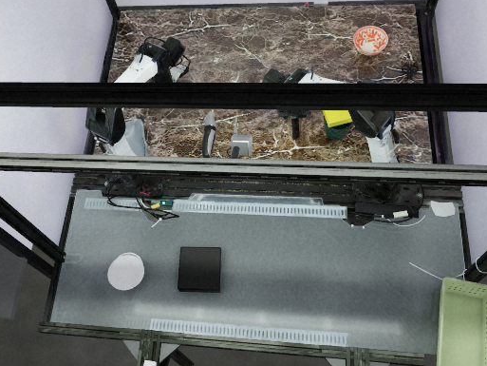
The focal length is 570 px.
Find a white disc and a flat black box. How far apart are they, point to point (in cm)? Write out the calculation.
White disc: pixel (133, 270), depth ≈ 169.2 cm
Flat black box: pixel (207, 274), depth ≈ 167.3 cm
Difference in the image plane ≈ 21.9 cm
Depth difference = 169.2 - 167.3 = 1.9 cm
Straight-line distance = sqrt(difference in the image plane^2 + depth difference^2) = sqrt(21.9^2 + 1.9^2) = 22.0 cm
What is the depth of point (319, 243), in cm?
170.1
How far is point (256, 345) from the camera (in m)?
1.59
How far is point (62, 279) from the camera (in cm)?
177.2
